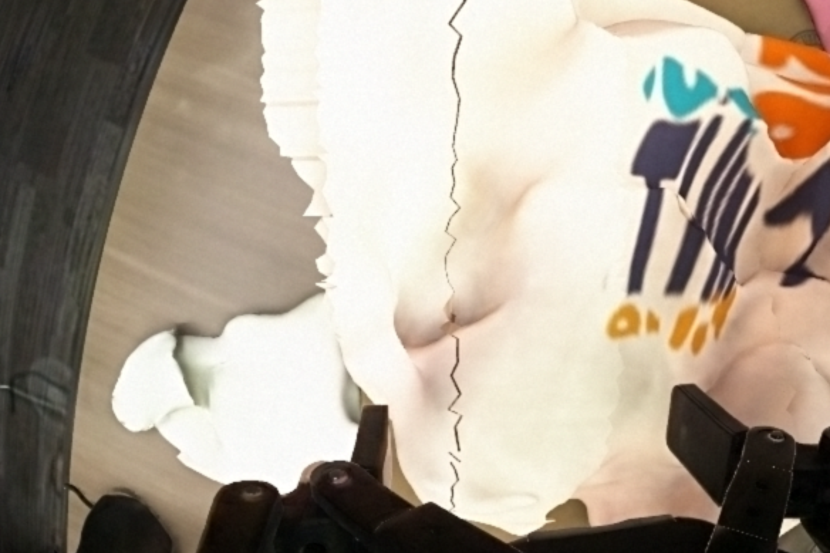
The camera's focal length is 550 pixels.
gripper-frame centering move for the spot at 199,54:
24.2 cm to the left, 18.3 cm up
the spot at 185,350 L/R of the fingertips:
left
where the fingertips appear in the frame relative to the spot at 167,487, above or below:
above
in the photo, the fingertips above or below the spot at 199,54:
below
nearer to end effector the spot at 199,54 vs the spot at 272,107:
the spot at 272,107
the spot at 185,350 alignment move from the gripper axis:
26.2 cm to the left, 9.2 cm down
